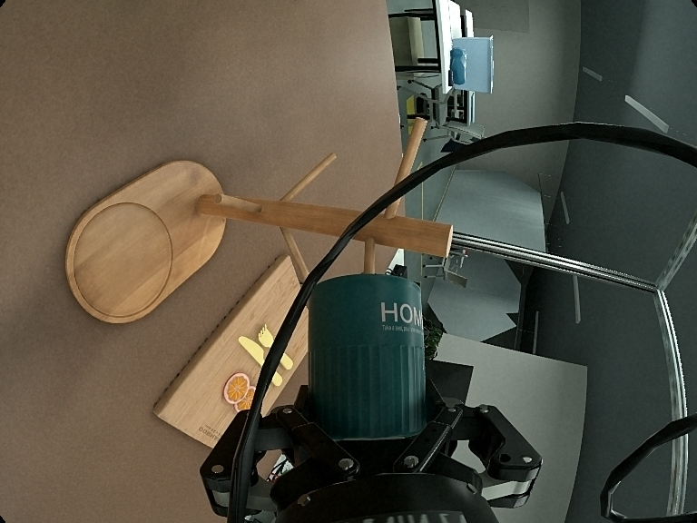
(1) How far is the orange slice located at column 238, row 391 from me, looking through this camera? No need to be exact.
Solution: 42 centimetres
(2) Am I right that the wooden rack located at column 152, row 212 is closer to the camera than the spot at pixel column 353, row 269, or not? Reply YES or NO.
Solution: YES
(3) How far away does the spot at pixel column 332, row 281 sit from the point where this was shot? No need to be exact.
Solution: 18 centimetres
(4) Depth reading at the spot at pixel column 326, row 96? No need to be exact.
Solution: 51 centimetres
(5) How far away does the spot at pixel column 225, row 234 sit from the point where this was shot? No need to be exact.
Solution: 38 centimetres
